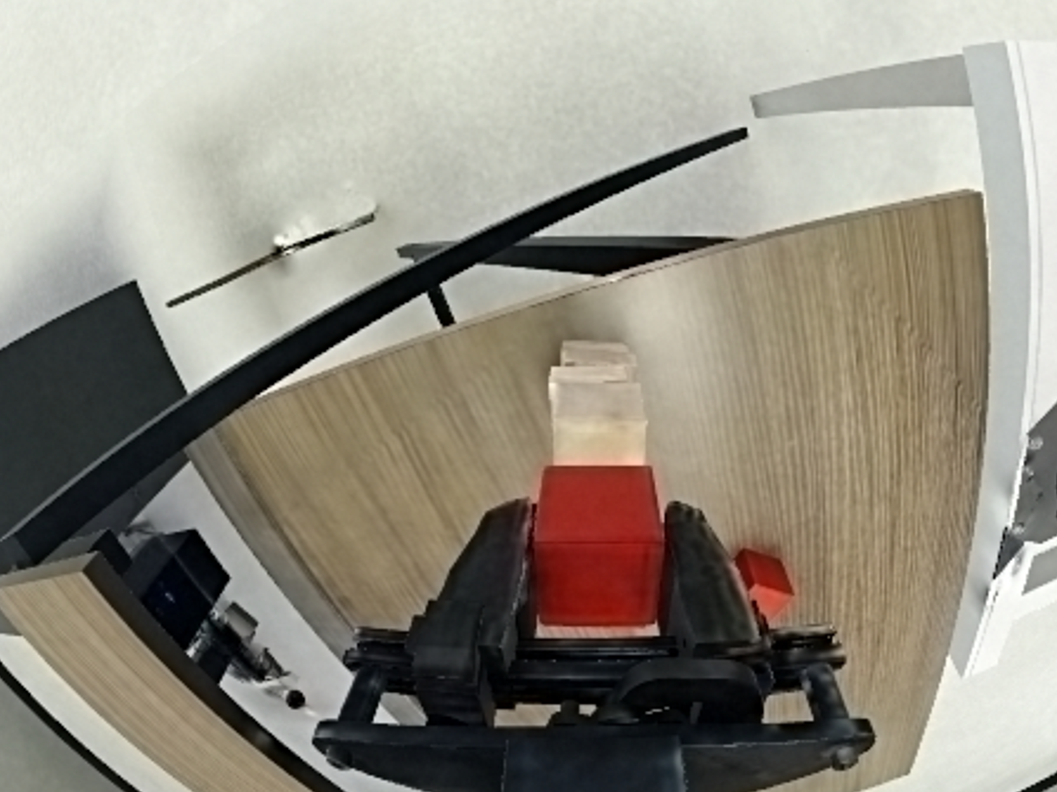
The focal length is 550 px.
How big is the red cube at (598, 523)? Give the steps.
True size ≈ 4.1 cm
Endpoints: (598, 466), (598, 626)
Size in pixels = 626 − 466 = 160 px
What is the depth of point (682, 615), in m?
0.099
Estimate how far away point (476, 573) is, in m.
0.110
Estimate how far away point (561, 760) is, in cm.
7.3
